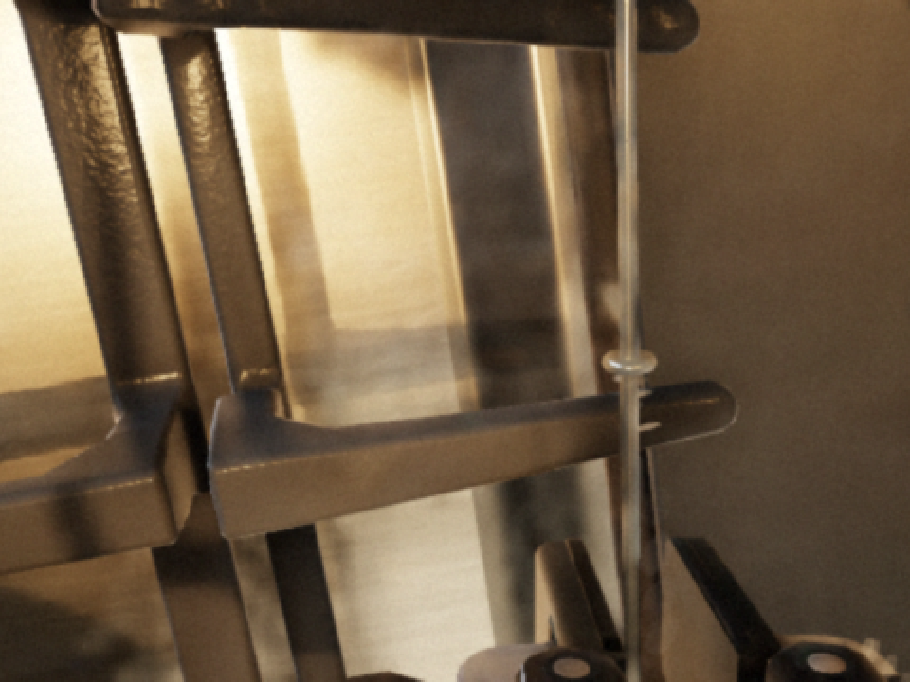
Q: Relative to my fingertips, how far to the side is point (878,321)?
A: 0.054 m right
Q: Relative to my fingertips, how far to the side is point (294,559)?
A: 0.050 m left
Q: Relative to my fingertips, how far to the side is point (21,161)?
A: 0.104 m left
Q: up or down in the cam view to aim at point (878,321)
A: Up
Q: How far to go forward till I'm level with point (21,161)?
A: 0.067 m
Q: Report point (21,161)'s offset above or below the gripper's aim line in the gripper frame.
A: 0.061 m up
